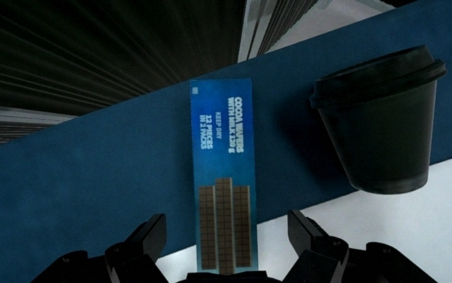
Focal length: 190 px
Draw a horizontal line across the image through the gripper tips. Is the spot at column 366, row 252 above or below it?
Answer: The spot at column 366, row 252 appears below the gripper tips in the image.
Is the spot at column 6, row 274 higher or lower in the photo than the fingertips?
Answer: In the photo, the spot at column 6, row 274 appears lower than the fingertips.
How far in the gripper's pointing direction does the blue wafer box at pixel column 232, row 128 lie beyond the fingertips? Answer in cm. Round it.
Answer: 2 cm more.
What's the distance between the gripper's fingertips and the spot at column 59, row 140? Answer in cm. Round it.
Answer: 20 cm, roughly.
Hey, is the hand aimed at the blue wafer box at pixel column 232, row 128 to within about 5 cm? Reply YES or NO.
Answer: NO
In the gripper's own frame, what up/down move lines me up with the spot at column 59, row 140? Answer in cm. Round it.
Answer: It's 6 cm up in the gripper's frame.
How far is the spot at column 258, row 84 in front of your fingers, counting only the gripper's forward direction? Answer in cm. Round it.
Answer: The spot at column 258, row 84 is 7 cm ahead.
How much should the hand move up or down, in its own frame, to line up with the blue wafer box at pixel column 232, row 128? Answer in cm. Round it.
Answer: You'd move 7 cm up.
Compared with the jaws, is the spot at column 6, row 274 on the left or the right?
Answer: Hmm, left.
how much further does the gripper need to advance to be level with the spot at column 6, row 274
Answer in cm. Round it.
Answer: Roughly 7 cm.
